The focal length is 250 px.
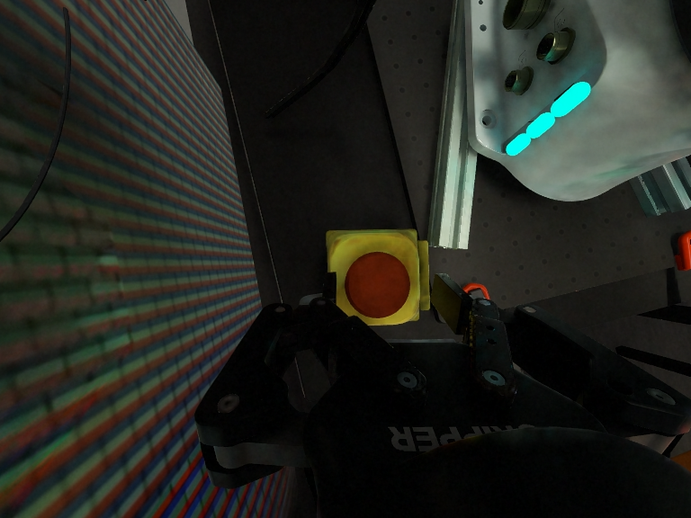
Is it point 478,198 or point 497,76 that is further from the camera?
point 478,198

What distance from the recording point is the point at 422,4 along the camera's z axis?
0.836 feet

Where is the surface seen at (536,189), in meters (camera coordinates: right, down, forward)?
(0.167, -0.061, 0.217)

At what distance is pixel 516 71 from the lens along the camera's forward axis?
180 millimetres

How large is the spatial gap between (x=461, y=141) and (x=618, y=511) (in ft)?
0.856

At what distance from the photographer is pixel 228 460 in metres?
0.066

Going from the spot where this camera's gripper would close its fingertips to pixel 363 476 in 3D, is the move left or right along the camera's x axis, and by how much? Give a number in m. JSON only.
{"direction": "left", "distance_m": 0.022}

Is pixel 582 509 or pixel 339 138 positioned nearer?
pixel 582 509

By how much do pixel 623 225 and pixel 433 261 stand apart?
0.205 m

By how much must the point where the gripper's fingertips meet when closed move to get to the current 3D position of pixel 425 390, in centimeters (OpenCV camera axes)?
(-0.4, 2.0, -10.5)

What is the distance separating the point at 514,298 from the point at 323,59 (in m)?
0.316

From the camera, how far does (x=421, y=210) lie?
250 mm

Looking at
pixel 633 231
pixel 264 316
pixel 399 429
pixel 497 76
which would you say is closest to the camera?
pixel 399 429

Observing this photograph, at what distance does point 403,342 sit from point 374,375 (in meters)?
0.027

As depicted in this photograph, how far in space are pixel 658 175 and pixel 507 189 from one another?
13.7 centimetres

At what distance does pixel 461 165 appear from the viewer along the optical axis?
23.4 cm

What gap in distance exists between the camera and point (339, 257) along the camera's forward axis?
7.34 inches

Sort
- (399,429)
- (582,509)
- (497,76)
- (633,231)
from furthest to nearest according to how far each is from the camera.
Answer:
(633,231)
(497,76)
(399,429)
(582,509)

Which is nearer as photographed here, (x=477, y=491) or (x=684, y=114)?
(x=477, y=491)

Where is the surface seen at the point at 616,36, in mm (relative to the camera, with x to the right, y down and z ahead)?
(142, -117, 130)

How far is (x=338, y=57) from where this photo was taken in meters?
0.184

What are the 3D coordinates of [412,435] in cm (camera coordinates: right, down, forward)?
(1.7, 4.4, 6.2)

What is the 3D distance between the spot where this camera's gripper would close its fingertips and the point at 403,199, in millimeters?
125

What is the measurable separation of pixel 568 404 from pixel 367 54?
32.5 centimetres

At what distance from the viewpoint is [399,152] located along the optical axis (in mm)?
250

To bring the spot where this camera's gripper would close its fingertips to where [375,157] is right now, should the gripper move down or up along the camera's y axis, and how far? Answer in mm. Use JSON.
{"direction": "up", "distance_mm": 123}

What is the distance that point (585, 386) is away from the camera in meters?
0.083
